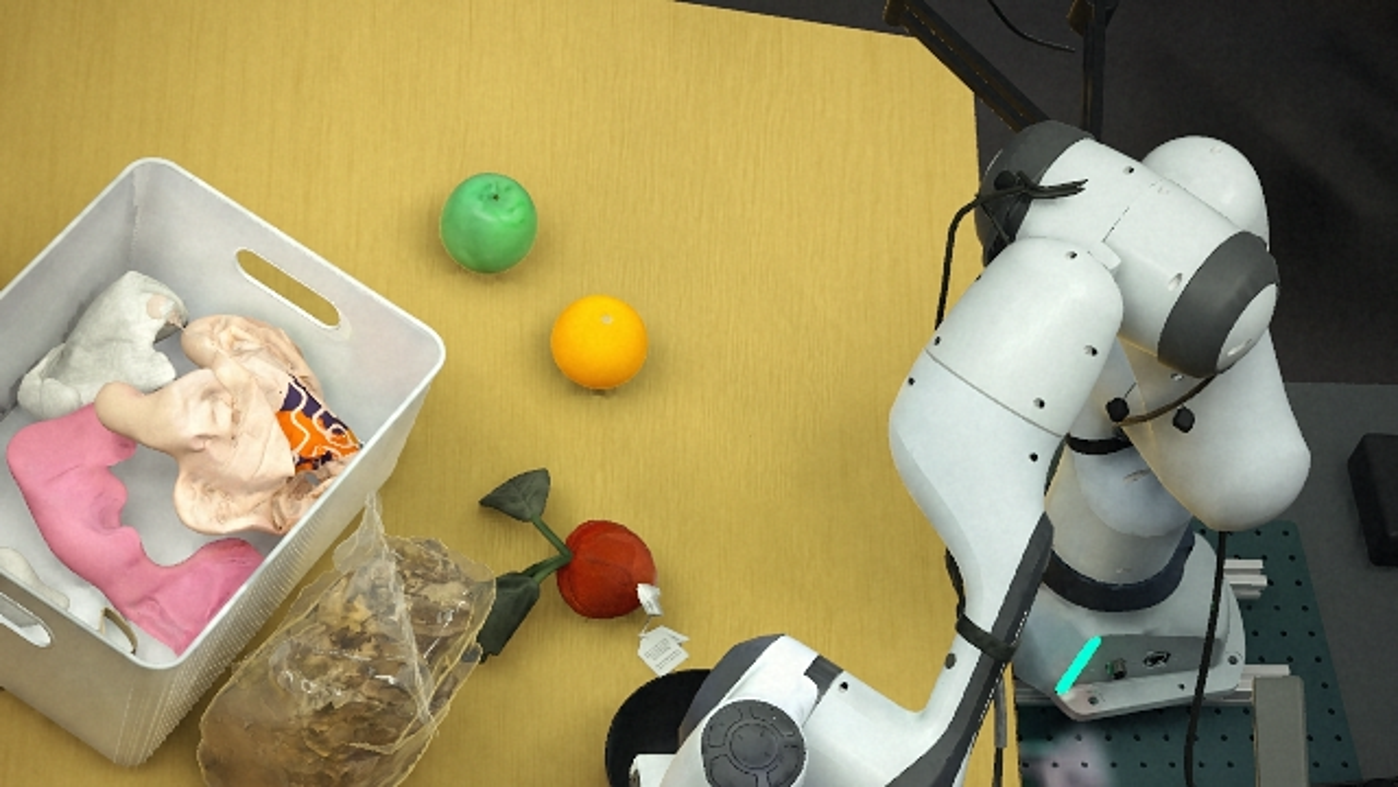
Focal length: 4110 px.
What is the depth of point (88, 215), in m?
3.090
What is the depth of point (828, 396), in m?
3.363
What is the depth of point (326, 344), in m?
3.168
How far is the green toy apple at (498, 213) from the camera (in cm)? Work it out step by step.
Physical span: about 8.1 cm
Edges: (453, 259), (524, 189)
Span in the image = sqrt((524 - 453)^2 + (259 - 189)^2) = 100 px
Distance from the camera = focal length * physical span / span in the image = 4110 * 8.1 / 100 = 332.9 cm
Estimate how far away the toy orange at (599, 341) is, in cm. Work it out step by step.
Physical span: about 7.6 cm
Edges: (566, 308), (633, 375)
Span in the image = sqrt((633 - 566)^2 + (375 - 308)^2) = 95 px
Distance from the camera = focal length * physical span / span in the image = 4110 * 7.6 / 95 = 328.8 cm
